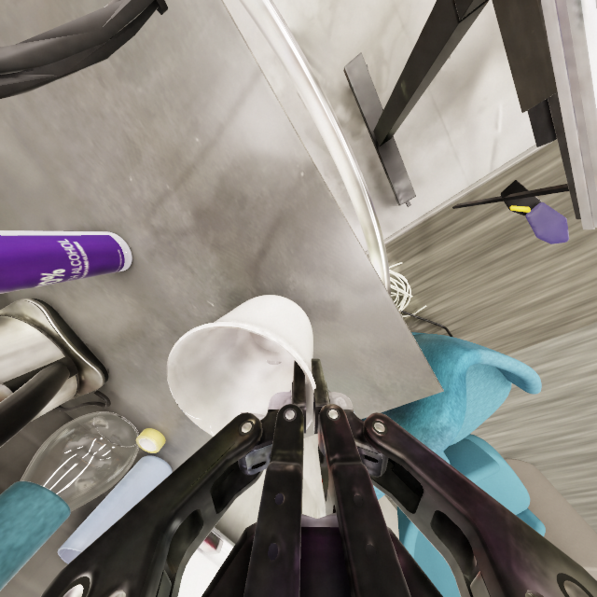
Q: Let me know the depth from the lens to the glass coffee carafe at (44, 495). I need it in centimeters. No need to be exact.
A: From the lens, the glass coffee carafe at (44, 495) is about 24 cm away.
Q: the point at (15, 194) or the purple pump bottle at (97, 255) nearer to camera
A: The point at (15, 194) and the purple pump bottle at (97, 255) differ in depth, and the closer of them is the purple pump bottle at (97, 255).
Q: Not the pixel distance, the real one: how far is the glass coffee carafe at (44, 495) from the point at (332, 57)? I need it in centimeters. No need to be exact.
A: The estimated distance from the point at (332, 57) to the glass coffee carafe at (44, 495) is 145 cm.
